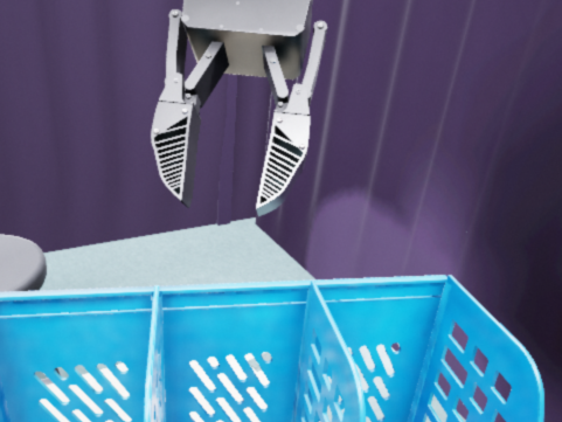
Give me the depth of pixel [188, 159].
27.7 cm.
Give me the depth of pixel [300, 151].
27.2 cm.
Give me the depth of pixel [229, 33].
27.6 cm.
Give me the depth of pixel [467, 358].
24.9 cm.
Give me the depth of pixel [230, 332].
25.5 cm.
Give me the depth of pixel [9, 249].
108.8 cm.
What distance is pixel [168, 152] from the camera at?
27.2 cm.
